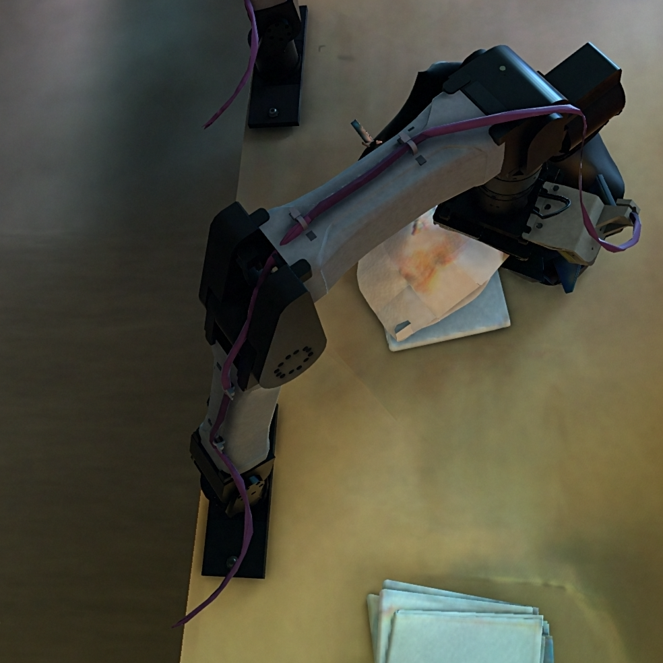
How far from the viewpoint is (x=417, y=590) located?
79.7cm

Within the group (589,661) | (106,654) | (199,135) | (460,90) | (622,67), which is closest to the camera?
(460,90)

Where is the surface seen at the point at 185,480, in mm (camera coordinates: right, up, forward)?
(-329, -335, 1703)

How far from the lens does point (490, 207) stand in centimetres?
69.7

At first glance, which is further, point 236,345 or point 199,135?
point 199,135

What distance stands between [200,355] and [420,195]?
4.350 ft

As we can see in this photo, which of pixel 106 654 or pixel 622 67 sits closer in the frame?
pixel 622 67

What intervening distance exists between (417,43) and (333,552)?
0.729 metres

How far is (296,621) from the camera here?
858 millimetres

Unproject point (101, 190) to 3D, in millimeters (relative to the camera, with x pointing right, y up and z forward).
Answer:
(-613, 376, 2015)

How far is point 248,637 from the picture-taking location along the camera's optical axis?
861 millimetres

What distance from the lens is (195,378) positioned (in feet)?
5.858

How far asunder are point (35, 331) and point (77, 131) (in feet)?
1.932

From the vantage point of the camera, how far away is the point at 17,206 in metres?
2.038

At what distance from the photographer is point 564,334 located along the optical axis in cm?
92.7

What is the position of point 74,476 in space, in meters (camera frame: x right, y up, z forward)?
(-0.595, -0.335, 1.747)

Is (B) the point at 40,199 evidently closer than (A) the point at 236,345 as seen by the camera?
No

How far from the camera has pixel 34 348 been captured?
1.880 meters

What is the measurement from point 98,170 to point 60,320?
0.433 m

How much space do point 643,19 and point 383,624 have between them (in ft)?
2.891

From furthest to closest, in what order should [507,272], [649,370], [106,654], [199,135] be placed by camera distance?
[199,135], [106,654], [507,272], [649,370]

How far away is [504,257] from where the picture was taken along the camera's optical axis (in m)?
0.881

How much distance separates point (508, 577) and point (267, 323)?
0.485 metres
